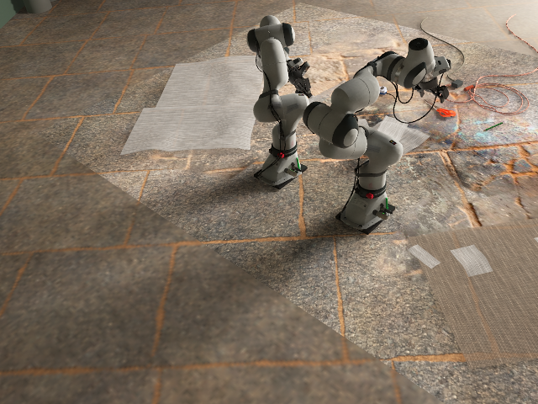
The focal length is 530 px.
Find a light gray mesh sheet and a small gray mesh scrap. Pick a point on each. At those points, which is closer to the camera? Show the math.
Light gray mesh sheet: pixel (220, 74), depth ≈ 342.6 cm
Small gray mesh scrap: pixel (419, 251), depth ≈ 209.3 cm
Compare the depths: 209.3 < 342.6
Closer: small gray mesh scrap
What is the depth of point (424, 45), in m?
1.91
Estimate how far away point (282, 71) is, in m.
2.31
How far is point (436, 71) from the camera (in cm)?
201.8
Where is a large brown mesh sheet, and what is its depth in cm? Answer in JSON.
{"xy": [472, 312], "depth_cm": 184.9}
